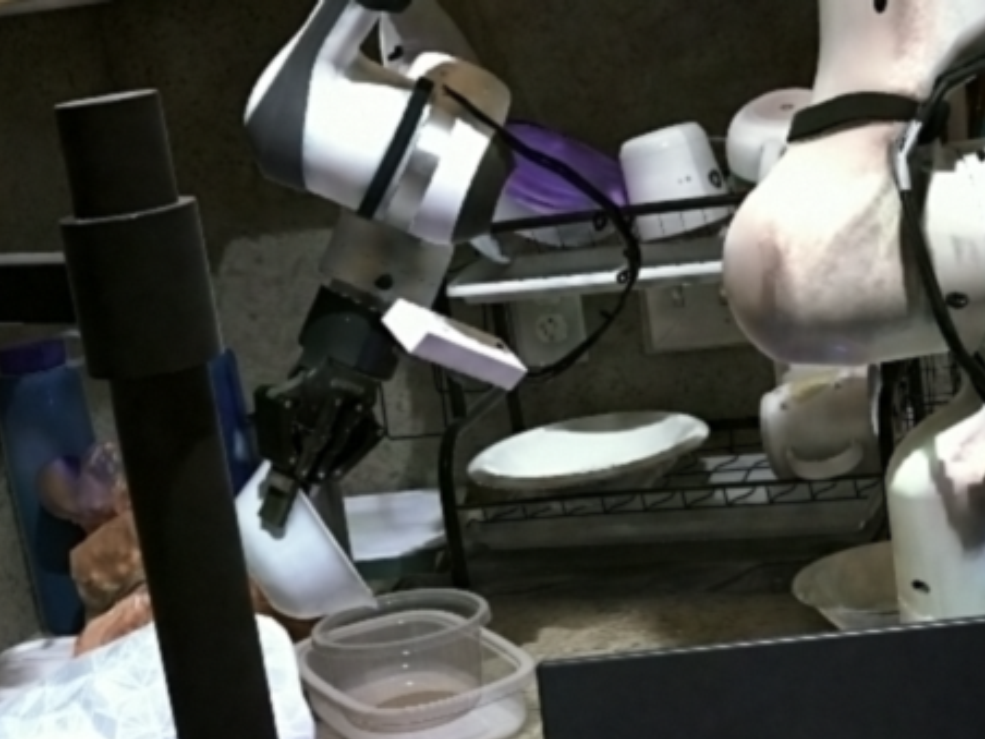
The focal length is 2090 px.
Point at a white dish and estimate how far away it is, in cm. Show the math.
Position in the image: (539, 471)
Edges: (471, 464), (701, 444)
Apparent span = √((701 - 471)² + (464 - 444)²) = 231 px
True span ≈ 22.1 cm
Distance = focal length × true span / apparent span = 2090 × 22.1 / 231 = 200.0 cm
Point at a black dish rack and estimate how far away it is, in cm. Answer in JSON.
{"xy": [445, 467], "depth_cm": 190.2}
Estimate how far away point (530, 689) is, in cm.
164.3
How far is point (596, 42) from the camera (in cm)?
204.5
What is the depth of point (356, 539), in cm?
206.2
